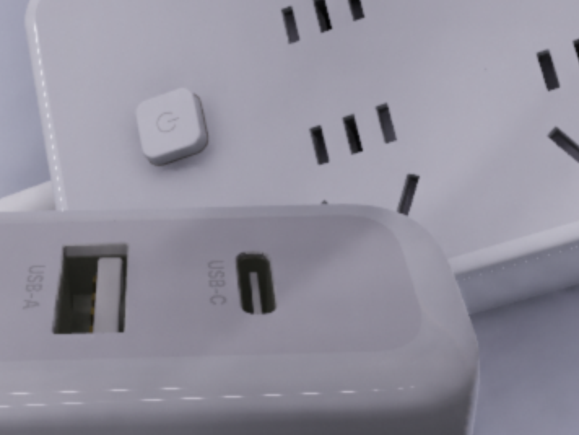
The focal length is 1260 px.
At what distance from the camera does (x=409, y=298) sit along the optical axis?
0.095m

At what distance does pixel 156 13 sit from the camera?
0.251 metres

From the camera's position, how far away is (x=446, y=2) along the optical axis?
234 millimetres

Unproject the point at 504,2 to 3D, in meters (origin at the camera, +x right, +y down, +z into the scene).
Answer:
(0.038, -0.038, 0.230)

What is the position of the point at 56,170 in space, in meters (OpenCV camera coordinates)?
(-0.046, -0.009, 0.248)

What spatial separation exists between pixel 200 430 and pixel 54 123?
0.173 meters

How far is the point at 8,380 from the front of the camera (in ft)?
0.278

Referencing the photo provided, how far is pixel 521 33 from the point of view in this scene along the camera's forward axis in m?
0.228

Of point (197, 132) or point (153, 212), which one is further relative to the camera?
point (197, 132)

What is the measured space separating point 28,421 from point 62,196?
0.165m

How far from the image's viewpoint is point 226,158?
0.779 ft

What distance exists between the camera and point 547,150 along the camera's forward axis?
220 millimetres

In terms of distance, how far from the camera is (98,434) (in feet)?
0.278

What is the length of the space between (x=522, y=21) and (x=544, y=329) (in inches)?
2.27

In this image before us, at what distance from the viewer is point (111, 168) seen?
24.4 centimetres

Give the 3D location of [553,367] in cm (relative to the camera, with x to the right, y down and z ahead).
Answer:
(4.9, 2.8, 23.9)

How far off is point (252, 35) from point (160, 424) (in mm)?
166

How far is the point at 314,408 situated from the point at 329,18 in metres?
0.171

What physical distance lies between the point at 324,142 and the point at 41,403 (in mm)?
156
